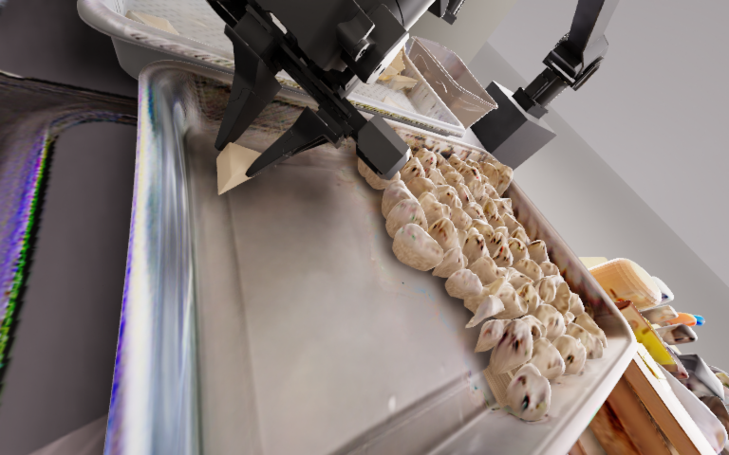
From the lens, the spot at (469, 153) is about 0.439 m away.
The spot at (469, 153) and the spot at (352, 142) are 0.224 m apart.
Of the spot at (585, 344) and the spot at (96, 100), the one with the larger depth is the spot at (585, 344).
The spot at (56, 141) is at a depth of 0.178 m.
The camera sees the spot at (352, 142) at a depth of 0.318 m.
Straight-line distance, the spot at (154, 14) to the spot at (56, 141): 0.215 m.
The z-distance from the camera to the spot at (116, 144) is 0.197 m.
From the lens, the spot at (154, 14) is about 0.295 m away.
